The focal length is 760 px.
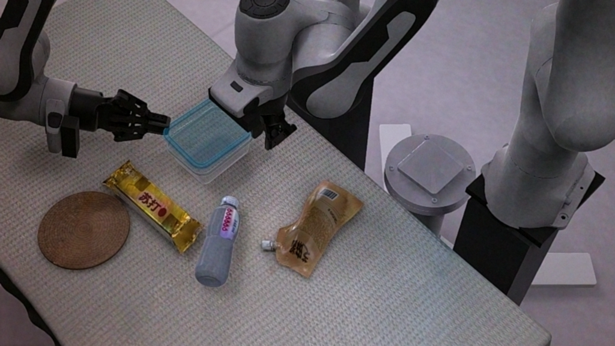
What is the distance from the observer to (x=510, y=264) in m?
1.443

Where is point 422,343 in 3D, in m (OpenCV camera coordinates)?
(0.189, 0.280, 1.256)

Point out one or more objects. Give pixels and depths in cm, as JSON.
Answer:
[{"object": "brown round coaster", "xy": [87, 236], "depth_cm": 136.5}, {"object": "brown spouted pouch", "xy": [342, 205], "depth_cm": 138.7}, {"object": "yellow snack package", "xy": [139, 196], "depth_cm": 137.1}, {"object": "translucent plastic bottle", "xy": [213, 256], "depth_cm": 128.5}]

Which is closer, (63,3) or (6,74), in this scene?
(6,74)

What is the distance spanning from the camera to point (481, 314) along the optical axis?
128.5cm

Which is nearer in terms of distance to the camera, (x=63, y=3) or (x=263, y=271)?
(x=263, y=271)

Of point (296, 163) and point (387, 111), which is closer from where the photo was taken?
point (296, 163)

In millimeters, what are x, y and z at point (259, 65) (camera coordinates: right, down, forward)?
(-70, -155, 1105)

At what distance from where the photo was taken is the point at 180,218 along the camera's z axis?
1.346 metres

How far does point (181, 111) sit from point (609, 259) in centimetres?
132.4

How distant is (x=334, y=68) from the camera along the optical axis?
39.62 inches

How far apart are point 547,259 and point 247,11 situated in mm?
1407

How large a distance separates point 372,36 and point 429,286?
0.523 metres

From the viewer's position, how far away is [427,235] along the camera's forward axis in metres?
1.373

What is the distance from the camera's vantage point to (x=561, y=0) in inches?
40.47

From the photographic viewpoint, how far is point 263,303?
1.298 m

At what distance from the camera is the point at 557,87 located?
3.502 feet
